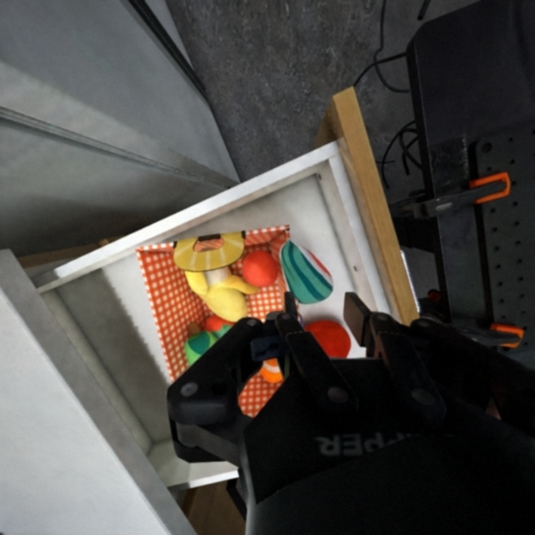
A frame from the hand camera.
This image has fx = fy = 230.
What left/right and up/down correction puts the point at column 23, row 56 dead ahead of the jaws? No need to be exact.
Adjust 0.21 m to the left and 0.17 m up.
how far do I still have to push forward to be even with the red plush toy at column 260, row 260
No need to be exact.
It's 0.14 m.
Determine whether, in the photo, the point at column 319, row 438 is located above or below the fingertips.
The point at column 319, row 438 appears below the fingertips in the photo.
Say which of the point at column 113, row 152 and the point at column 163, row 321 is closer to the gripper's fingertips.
It would be the point at column 163, row 321.
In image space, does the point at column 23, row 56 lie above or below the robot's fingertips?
The point at column 23, row 56 appears above the robot's fingertips in the photo.
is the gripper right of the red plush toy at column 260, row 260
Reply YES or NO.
YES.
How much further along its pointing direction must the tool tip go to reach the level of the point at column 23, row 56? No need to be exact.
0.04 m.
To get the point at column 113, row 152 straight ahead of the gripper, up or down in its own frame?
To aim directly at the point at column 113, row 152, the end effector must shift, in its own frame, up.
